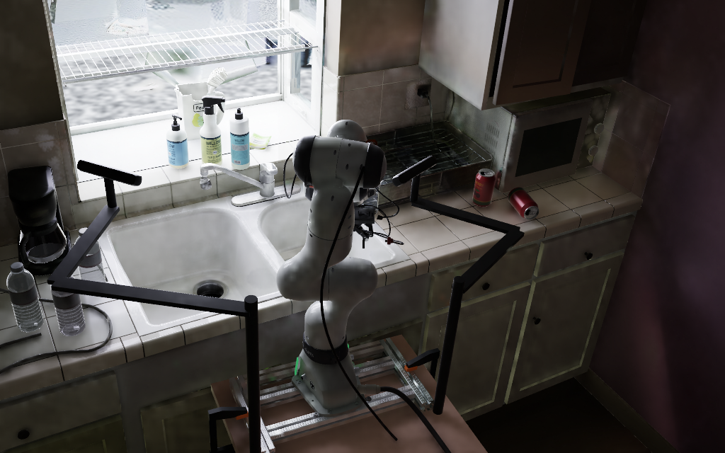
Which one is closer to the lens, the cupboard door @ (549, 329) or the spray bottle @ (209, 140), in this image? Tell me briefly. Going with the spray bottle.
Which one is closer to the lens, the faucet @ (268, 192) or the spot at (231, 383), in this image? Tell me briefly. Going with the spot at (231, 383).
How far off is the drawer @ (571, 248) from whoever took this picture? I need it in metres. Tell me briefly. 2.63 m.
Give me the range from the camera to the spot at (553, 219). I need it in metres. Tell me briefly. Roughly 2.55 m from the viewpoint.
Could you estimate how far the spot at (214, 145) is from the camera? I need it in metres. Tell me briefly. It's roughly 2.47 m from the lens.
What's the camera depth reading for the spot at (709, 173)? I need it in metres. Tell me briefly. Maybe 2.43 m.
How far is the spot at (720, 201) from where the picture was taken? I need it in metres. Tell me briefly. Depth: 2.42 m.
